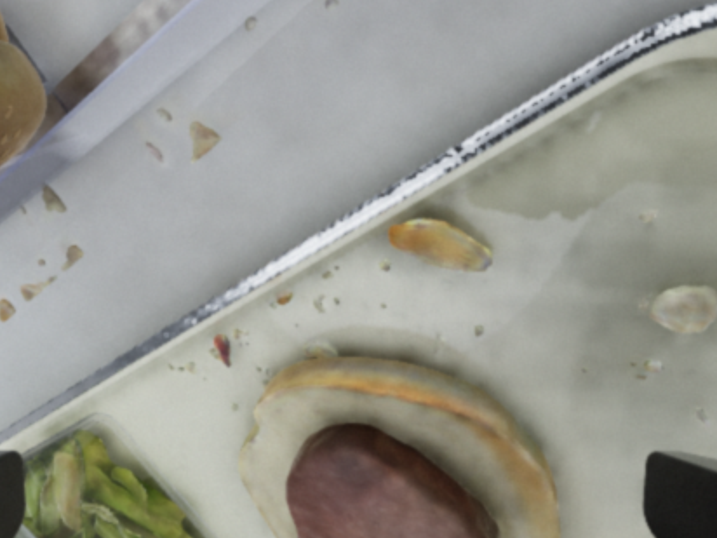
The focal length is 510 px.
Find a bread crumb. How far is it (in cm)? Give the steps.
Pixel: (688, 316)
Edges: (684, 285), (684, 332)
Size in the image = 332 - 285 = 47 px
True size ≈ 1.0 cm
Distance from the camera = focal length * true size / size in the image = 510 * 1.0 / 47 = 10.9 cm
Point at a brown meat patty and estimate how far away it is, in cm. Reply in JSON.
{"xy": [369, 533], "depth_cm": 13.5}
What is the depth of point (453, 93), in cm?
11.3
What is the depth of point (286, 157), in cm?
13.2
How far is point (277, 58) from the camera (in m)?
0.123
